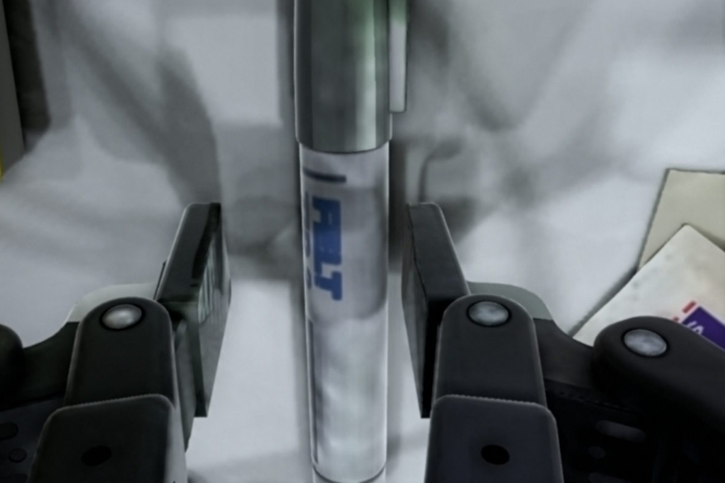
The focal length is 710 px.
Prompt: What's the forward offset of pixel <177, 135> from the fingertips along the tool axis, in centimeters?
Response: 0.9 centimeters

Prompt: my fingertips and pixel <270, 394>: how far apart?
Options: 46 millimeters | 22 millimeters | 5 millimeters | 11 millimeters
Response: 46 millimeters

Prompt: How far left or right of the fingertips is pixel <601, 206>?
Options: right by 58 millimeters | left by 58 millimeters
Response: right by 58 millimeters

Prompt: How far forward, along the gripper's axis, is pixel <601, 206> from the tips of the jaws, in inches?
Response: 0.3 inches

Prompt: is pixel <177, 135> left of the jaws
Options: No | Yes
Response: Yes

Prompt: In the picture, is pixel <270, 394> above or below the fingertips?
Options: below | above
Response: below

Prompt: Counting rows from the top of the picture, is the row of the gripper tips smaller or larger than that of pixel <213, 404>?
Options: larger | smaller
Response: smaller

